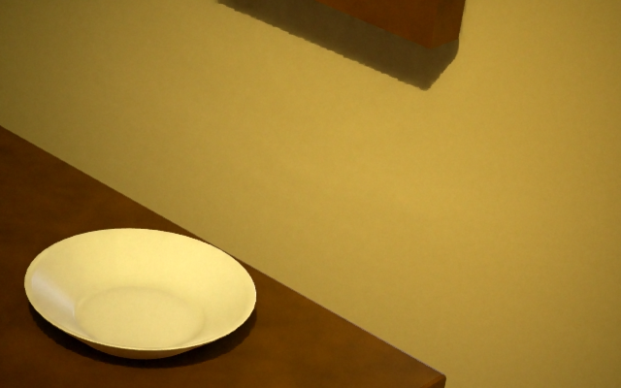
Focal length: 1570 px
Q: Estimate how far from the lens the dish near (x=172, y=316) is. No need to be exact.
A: around 1.2 meters
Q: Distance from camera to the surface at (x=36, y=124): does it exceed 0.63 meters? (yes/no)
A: yes
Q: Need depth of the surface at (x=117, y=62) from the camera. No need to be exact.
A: around 1.5 meters
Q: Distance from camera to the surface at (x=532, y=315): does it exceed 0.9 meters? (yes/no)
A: yes
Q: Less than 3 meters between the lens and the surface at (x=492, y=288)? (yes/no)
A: yes
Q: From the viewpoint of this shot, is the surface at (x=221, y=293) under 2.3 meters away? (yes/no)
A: yes
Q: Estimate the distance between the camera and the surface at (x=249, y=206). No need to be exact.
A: around 1.4 meters
